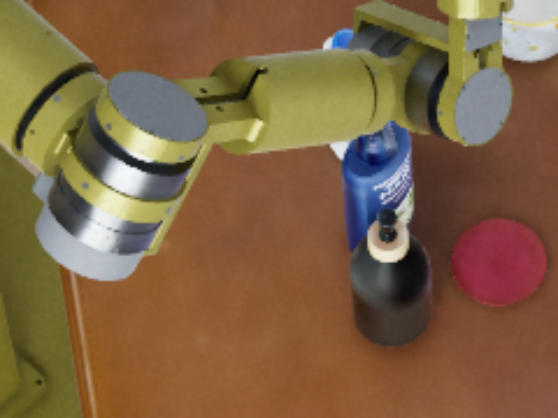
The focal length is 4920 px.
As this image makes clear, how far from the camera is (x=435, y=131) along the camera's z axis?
428.8 centimetres

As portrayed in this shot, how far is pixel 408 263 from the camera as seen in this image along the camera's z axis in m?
4.58

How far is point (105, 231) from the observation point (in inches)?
161.45

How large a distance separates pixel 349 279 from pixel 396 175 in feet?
0.36

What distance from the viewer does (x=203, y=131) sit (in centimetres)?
408.6

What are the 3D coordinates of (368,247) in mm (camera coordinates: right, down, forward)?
(83, 36, 4581)

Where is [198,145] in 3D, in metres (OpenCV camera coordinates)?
(-0.067, -0.053, 4.084)

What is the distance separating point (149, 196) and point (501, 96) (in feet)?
1.22

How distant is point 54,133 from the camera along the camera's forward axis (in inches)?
161.45

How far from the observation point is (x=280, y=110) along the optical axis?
162.95 inches

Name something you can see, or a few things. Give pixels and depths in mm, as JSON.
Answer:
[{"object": "red round coaster", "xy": [484, 247], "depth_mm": 4726}, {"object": "black pump bottle", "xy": [403, 300], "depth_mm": 4594}]

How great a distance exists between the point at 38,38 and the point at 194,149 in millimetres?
171

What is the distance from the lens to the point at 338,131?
4203 mm

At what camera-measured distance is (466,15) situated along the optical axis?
421.5 cm

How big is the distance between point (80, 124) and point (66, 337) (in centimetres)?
113.2

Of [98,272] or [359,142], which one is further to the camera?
[359,142]
